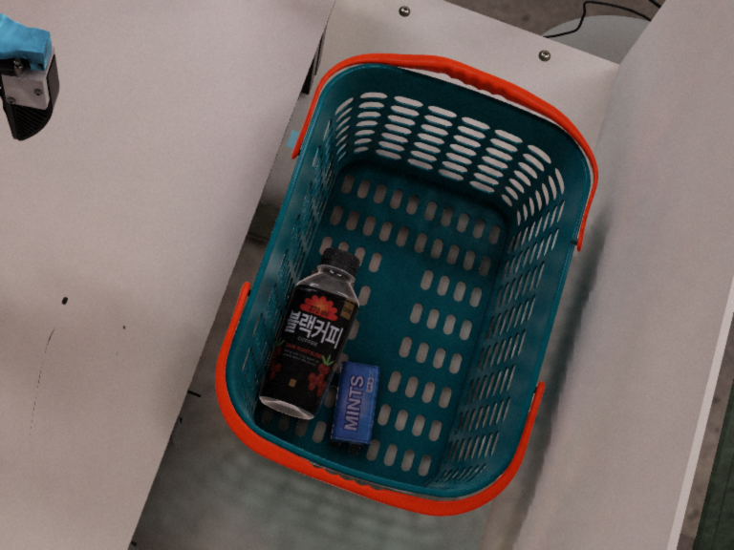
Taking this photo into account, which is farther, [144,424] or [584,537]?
[144,424]

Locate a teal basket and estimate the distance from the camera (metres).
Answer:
(368, 349), 1.230 metres

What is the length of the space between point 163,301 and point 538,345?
0.33 meters

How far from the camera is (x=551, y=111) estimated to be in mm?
1097

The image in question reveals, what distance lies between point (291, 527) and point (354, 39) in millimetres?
525

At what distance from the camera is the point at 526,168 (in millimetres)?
1305

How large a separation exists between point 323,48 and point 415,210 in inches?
8.13

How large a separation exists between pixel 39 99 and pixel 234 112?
256 millimetres

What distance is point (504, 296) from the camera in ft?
4.15

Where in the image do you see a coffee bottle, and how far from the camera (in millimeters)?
(298,362), 1151 millimeters

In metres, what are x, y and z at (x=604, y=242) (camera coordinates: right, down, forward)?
(0.215, -0.030, 1.102)

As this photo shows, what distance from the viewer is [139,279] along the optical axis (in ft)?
3.53

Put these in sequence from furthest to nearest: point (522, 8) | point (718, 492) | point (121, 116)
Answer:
point (522, 8) > point (718, 492) > point (121, 116)

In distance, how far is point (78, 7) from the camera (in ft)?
3.73

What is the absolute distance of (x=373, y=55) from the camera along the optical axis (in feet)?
3.61

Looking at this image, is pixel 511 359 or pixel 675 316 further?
pixel 511 359

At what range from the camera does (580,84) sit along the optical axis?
1339mm

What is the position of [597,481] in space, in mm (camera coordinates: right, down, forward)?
(160, 144, 845)

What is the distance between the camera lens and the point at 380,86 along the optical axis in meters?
1.13
